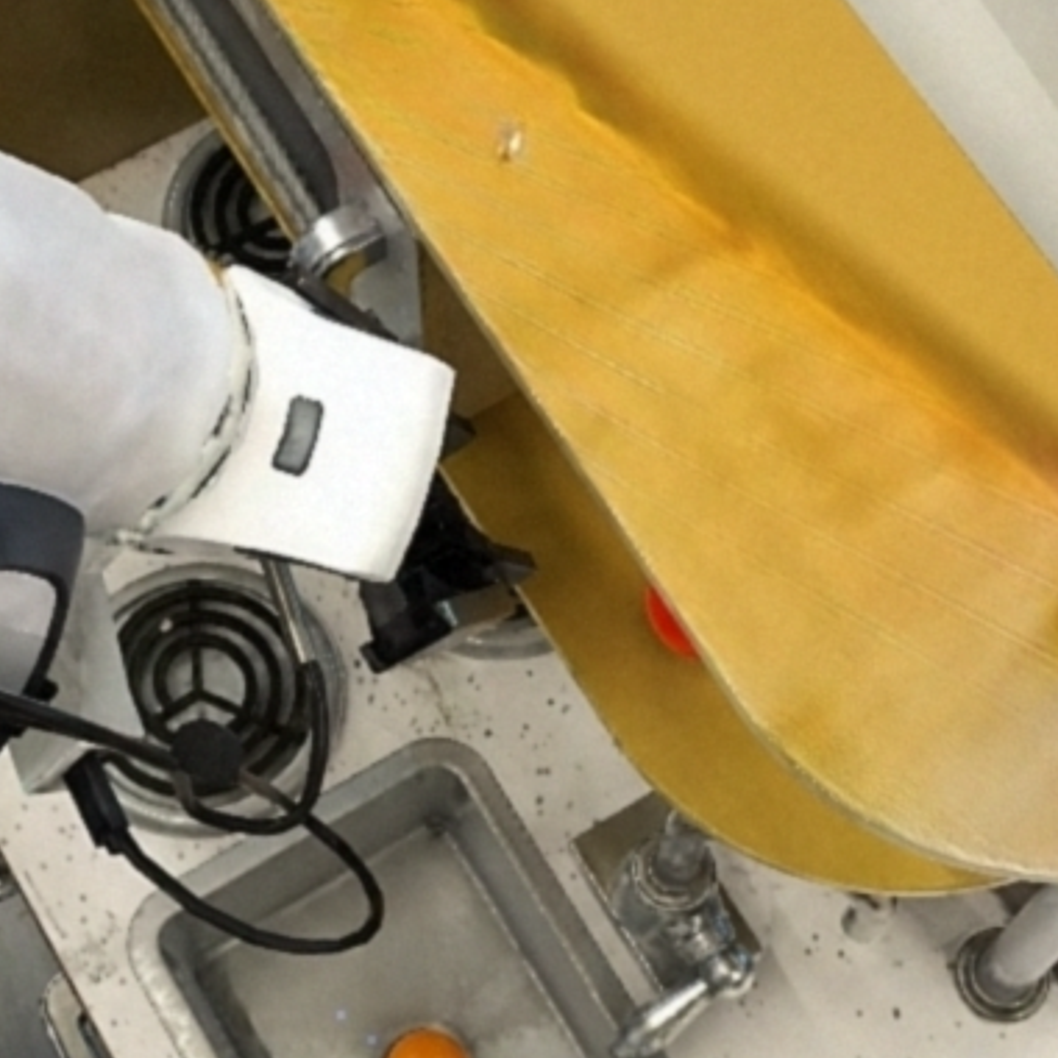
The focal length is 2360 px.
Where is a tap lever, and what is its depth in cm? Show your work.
Pixel: (677, 1003)
Edge pixels: (612, 1036), (744, 946)
Apparent span = √((744 − 612)² + (1036 − 946)²) = 160 px
Real span ≈ 7.2 cm
Depth = focal length × real span ÷ apparent span = 2360 × 7.2 ÷ 160 = 106.2 cm
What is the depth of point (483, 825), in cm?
111.6
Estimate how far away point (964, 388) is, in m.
0.739
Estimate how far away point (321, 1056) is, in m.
1.129
